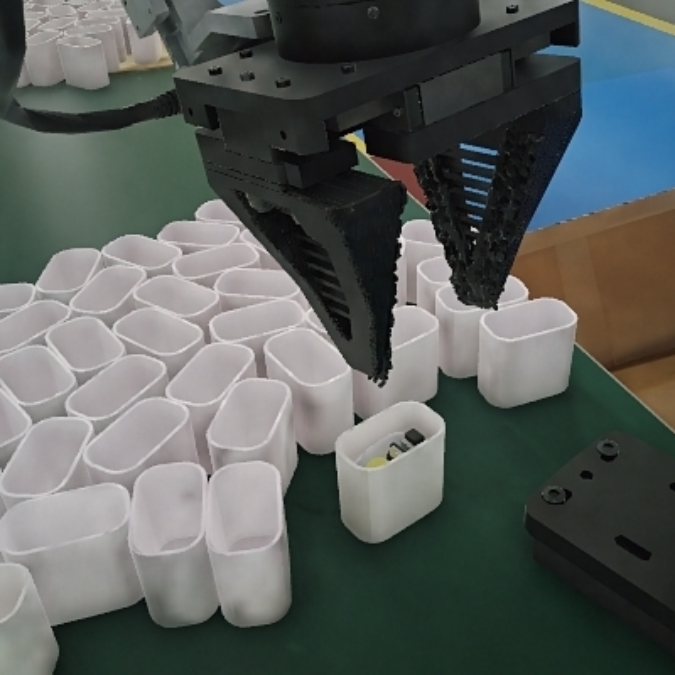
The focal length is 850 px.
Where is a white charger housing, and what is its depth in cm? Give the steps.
Position in the image: (395, 498)
Endpoints: (390, 407), (390, 536)
Size in the image = 536 − 407 = 129 px
Real size ≈ 5.5 cm
Distance from the camera = focal length × real size / size in the image = 850 × 5.5 / 129 = 36.2 cm
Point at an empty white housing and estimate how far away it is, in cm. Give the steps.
Position in the image: (534, 361)
Endpoints: (527, 302), (527, 403)
Size in the image = 403 − 302 = 101 px
Real size ≈ 5.1 cm
Distance from the camera = focal length × real size / size in the image = 850 × 5.1 / 101 = 42.9 cm
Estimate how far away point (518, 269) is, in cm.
97.7
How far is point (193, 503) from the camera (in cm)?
35.3
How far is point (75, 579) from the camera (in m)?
0.318
